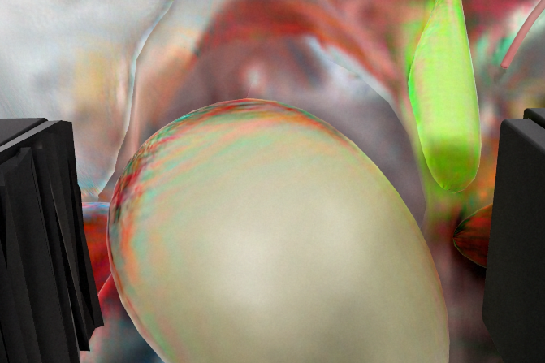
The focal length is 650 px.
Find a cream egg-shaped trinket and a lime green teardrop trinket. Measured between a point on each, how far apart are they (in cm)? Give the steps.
Cream egg-shaped trinket: at (235, 307), depth ≈ 7.7 cm
Lime green teardrop trinket: at (457, 129), depth ≈ 10.0 cm
Gap in the image plane ≈ 4.0 cm
Depth gap = 10.0 - 7.7 = 2.3 cm
Total distance = √(gap in the image plane² + depth gap²) = √(4.0² + 2.3²) = 4.6 cm
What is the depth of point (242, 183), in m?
0.081
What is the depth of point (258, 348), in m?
0.077
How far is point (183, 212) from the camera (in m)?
0.080
